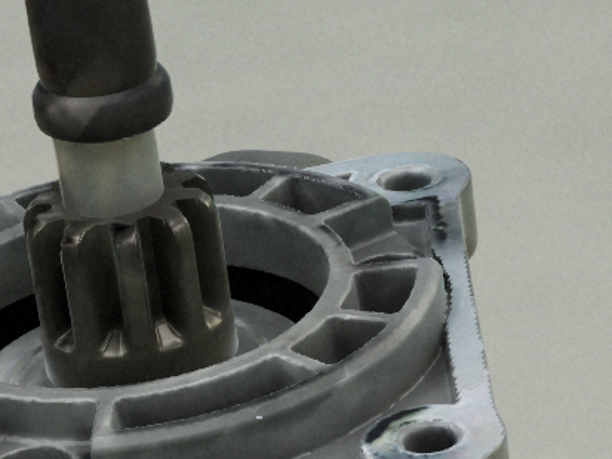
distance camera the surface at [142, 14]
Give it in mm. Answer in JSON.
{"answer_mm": 476}
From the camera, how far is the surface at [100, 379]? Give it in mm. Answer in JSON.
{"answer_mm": 488}
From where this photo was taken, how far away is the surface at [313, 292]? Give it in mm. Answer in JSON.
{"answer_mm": 509}
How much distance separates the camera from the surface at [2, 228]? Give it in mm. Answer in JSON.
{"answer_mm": 527}
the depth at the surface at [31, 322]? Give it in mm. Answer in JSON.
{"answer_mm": 523}
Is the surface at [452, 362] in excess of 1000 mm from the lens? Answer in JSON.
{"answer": false}
